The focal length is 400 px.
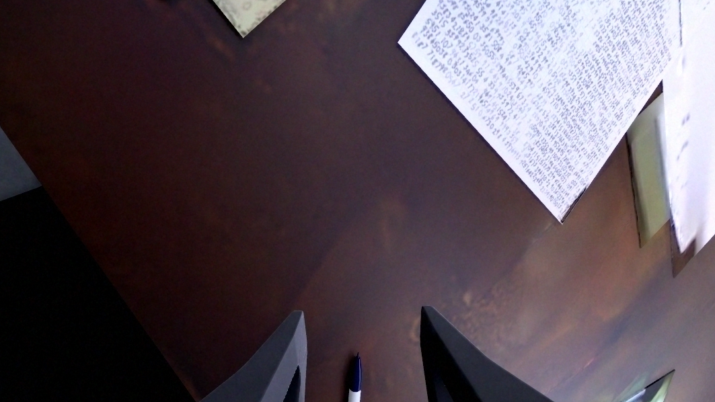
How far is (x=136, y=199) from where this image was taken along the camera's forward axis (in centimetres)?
16.6

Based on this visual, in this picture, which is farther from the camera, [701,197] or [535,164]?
[701,197]

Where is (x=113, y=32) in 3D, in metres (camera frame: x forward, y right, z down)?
(0.144, -0.088, -0.061)

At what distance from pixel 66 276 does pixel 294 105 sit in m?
0.994

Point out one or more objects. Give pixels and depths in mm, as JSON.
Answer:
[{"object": "white sheet", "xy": [706, 169], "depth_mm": 411}, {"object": "white pen", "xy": [352, 400], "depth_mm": 261}]

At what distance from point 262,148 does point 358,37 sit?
6.9 centimetres

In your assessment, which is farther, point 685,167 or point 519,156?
point 685,167

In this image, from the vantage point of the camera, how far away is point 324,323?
23.7 centimetres

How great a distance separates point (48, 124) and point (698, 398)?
96.6 cm

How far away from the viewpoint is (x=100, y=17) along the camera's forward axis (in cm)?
14.1

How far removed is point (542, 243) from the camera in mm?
318

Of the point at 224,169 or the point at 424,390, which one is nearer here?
the point at 224,169

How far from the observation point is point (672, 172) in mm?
379

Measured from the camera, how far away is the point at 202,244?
0.608ft

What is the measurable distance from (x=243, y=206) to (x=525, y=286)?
24.3cm

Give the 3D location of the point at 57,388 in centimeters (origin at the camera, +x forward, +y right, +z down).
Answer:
(98.4, -74.7, 46.7)

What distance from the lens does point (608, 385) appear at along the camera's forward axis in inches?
18.94

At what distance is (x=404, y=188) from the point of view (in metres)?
0.233
